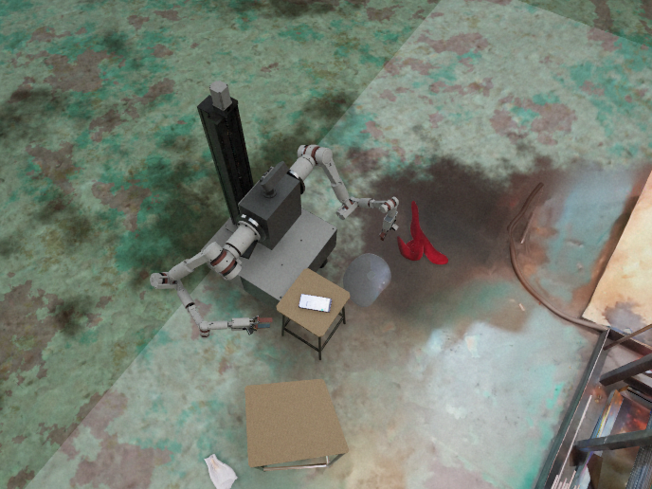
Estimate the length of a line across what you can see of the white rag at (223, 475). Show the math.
Real size ≈ 19.8 cm
Endpoints: (212, 454), (230, 488)
Apparent size = √((230 − 212)² + (488 − 454)²) = 38 px
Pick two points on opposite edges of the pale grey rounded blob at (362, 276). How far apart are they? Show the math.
Real size ≈ 25.9 cm
Endpoints: (349, 265), (381, 291)
Apparent size = √((381 − 349)² + (291 − 265)²) = 41 px
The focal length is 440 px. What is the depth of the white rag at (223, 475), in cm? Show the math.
Distance = focal length × real size ÷ apparent size = 440 × 19.8 ÷ 38 = 229.3 cm
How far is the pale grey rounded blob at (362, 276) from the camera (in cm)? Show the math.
Distance = focal length × real size ÷ apparent size = 440 × 25.9 ÷ 41 = 278.0 cm
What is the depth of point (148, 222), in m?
3.054
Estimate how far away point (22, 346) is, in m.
2.682
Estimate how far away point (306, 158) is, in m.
2.243
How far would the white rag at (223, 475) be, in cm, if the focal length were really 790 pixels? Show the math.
Distance = focal length × real size ÷ apparent size = 790 × 19.8 ÷ 38 = 411.6 cm
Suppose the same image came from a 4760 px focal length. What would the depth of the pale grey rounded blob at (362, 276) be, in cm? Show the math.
Distance = focal length × real size ÷ apparent size = 4760 × 25.9 ÷ 41 = 3006.9 cm
